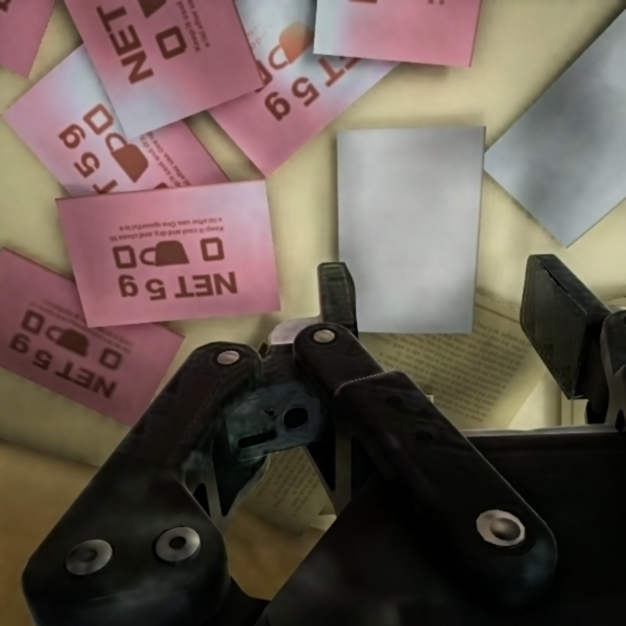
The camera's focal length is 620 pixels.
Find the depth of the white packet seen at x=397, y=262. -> The depth is 6.9 inches.
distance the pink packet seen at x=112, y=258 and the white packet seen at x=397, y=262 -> About 3.2 inches.
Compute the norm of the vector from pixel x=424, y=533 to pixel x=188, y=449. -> Approximately 1.5 inches.
